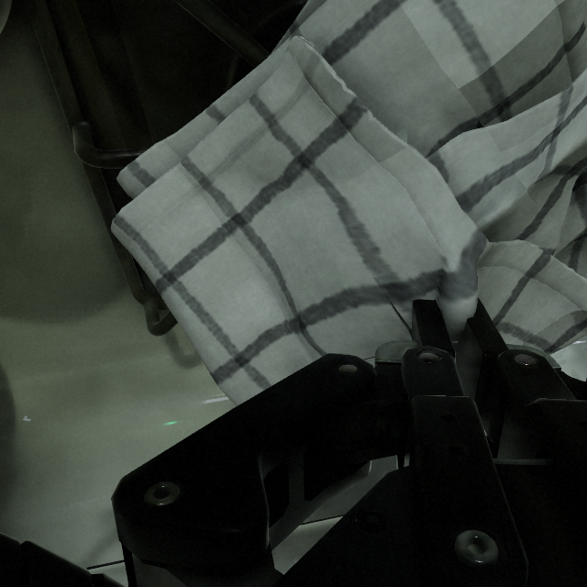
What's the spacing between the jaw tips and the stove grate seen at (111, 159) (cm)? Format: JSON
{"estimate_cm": 13.8}

